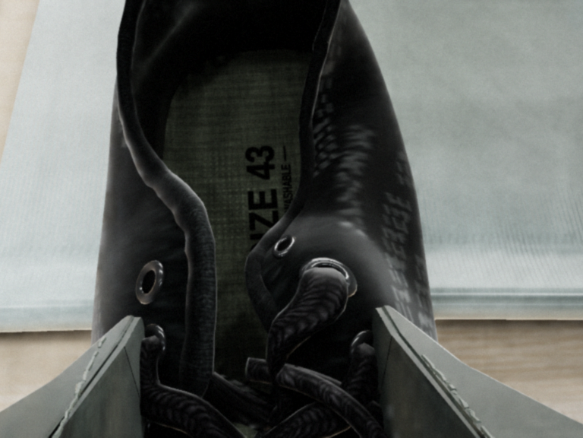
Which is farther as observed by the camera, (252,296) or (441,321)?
(441,321)

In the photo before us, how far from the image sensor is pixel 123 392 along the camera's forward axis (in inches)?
4.95

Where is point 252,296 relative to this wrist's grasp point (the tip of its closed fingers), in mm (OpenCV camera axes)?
(-1, -1, 3)

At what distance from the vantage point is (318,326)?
137 millimetres

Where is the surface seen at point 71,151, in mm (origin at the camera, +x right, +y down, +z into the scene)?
(-82, -25, 297)

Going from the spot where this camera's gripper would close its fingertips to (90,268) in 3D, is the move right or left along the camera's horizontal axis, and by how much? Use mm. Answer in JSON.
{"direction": "left", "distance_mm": 61}

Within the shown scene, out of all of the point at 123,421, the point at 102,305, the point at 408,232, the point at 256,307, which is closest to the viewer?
the point at 123,421

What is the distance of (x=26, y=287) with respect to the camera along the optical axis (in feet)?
0.848

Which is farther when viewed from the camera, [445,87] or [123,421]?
[445,87]

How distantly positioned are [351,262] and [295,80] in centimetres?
12.3

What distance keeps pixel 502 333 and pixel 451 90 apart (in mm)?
104

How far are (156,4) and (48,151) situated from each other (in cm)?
12.3

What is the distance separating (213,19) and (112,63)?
9.1 centimetres

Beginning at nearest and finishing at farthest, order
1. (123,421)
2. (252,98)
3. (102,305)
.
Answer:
(123,421) < (102,305) < (252,98)

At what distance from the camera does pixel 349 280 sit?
0.150 metres

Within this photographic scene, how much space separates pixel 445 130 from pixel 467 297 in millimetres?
77

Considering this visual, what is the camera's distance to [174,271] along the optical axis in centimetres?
14.6

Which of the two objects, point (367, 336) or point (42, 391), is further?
point (367, 336)

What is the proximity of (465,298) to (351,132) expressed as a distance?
8.9 cm

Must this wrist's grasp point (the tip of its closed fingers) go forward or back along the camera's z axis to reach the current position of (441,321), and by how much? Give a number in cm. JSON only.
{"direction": "forward", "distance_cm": 12.1}

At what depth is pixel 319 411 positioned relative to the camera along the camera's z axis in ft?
0.452

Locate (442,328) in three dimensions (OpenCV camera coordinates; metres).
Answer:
(0.049, 0.036, 0.265)

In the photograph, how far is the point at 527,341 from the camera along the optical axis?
0.861 ft

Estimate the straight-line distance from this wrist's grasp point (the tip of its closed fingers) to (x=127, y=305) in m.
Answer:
0.027

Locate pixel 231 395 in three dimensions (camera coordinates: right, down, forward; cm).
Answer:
(-1.0, 3.0, 13.8)

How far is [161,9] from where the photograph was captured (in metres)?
0.196

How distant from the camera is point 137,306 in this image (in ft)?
0.500
